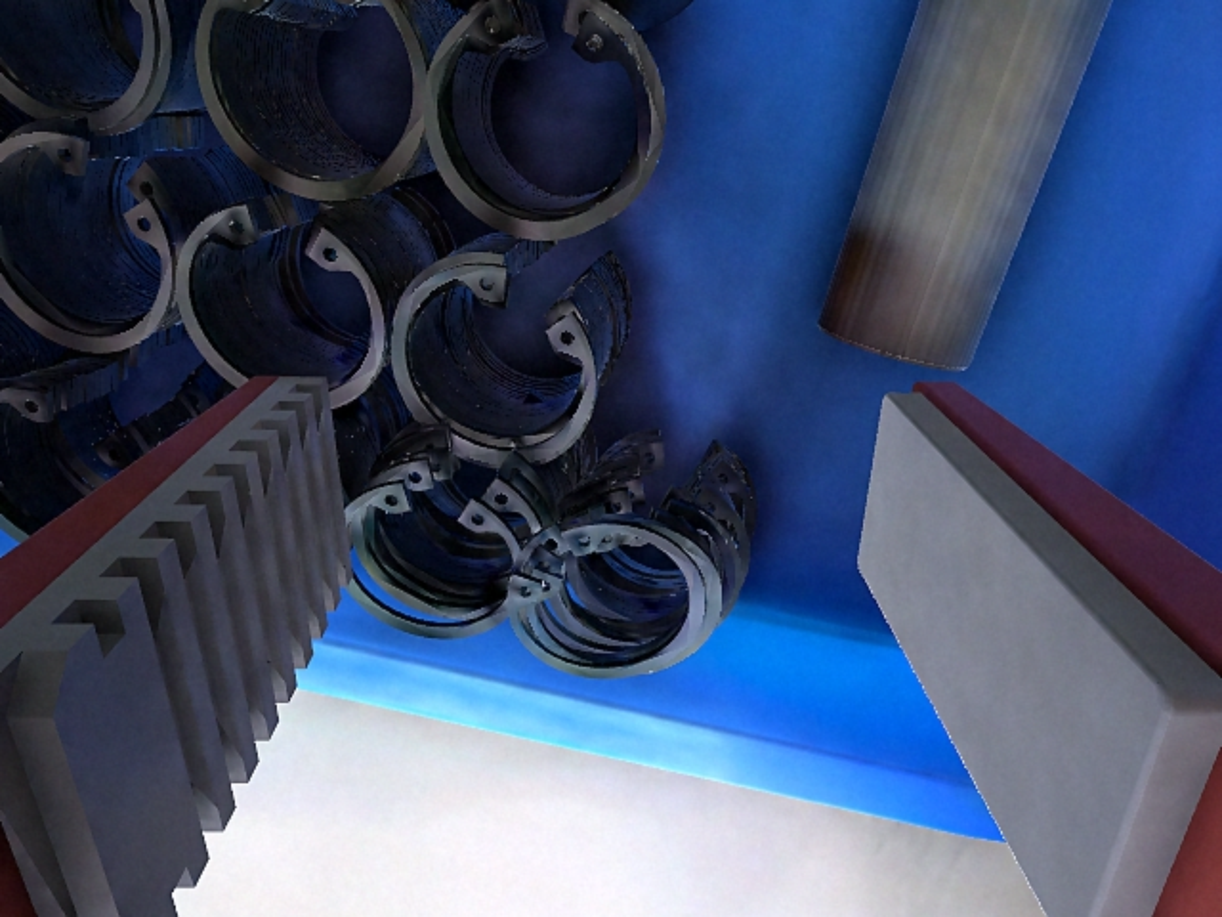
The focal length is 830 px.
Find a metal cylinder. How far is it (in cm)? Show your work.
Location: (936, 169)
Opposite edges: (878, 132), (1036, 194)
Size in pixels = √((1036 - 878)² + (194 - 132)²) = 170 px
Physical size ≈ 2.8 cm
Distance from the camera = focal length × physical size / size in pixels = 830 × 2.8 / 170 = 13.7 cm
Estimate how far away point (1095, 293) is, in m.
0.162
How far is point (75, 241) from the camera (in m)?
0.153
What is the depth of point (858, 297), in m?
0.147
